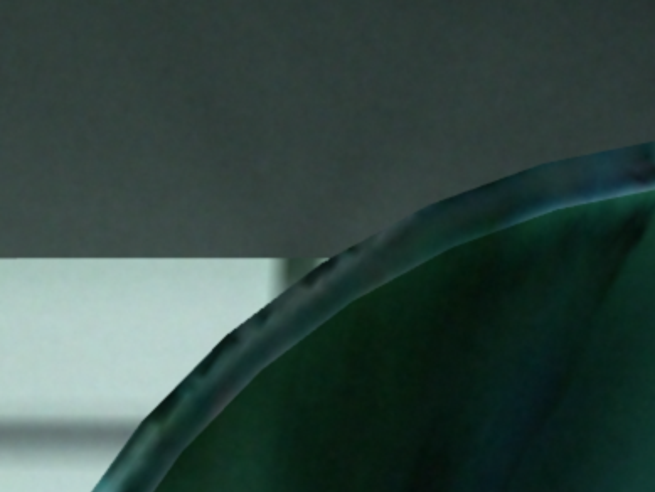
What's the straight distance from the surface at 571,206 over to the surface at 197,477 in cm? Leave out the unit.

7.0

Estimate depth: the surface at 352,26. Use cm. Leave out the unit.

56.0

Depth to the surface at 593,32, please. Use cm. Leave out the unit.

55.6

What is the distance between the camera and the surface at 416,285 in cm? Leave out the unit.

42.0

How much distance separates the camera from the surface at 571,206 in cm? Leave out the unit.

41.5

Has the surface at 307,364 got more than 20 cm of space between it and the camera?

Yes

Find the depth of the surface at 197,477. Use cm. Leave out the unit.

41.9

